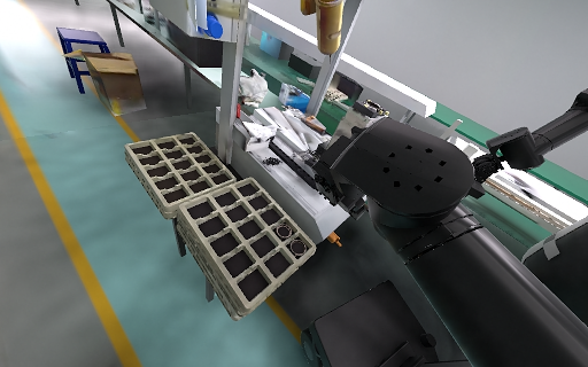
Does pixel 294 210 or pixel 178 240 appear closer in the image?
pixel 294 210

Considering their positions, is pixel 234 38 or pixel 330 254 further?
pixel 330 254

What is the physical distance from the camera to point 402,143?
0.168 m

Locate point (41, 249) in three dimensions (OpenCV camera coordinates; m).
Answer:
(-1.309, 0.343, 1.010)

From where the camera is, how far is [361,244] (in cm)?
167.0

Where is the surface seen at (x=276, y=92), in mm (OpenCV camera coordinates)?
(-134, -685, 1460)

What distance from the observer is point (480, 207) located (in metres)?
1.193

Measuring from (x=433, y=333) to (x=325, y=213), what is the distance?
58.48 inches

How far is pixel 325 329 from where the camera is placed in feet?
2.941

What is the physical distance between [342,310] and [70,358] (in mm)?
1182

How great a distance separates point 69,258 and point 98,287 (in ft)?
0.772

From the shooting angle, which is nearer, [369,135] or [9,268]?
[369,135]

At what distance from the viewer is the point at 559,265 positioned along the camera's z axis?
15.21 inches

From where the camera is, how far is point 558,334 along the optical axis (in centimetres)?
11.5

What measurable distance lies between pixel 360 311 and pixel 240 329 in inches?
24.98

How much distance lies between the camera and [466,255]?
14.6 centimetres

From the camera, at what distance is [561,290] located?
384mm
